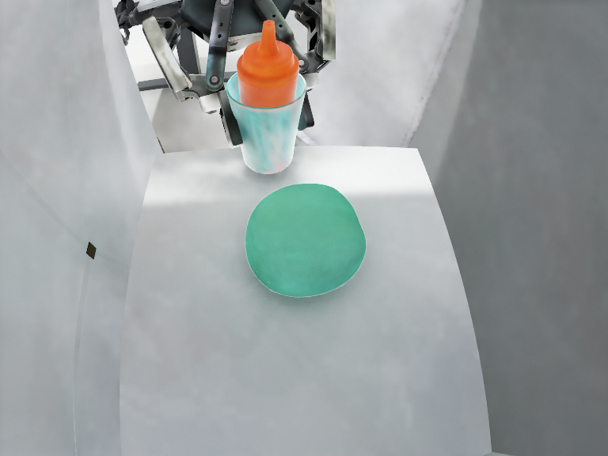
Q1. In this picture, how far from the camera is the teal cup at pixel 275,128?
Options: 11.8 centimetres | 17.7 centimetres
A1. 17.7 centimetres

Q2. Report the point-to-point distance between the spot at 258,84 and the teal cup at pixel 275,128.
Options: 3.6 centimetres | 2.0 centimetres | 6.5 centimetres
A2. 3.6 centimetres

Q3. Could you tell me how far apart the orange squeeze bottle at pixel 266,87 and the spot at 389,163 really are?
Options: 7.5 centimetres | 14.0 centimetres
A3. 14.0 centimetres

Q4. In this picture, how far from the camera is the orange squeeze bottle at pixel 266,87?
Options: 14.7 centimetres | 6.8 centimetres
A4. 14.7 centimetres

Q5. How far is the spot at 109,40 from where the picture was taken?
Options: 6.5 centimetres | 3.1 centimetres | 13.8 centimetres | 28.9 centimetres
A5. 13.8 centimetres

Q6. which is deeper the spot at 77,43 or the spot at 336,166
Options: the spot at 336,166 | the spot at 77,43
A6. the spot at 336,166

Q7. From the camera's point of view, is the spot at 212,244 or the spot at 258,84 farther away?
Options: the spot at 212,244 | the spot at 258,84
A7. the spot at 212,244

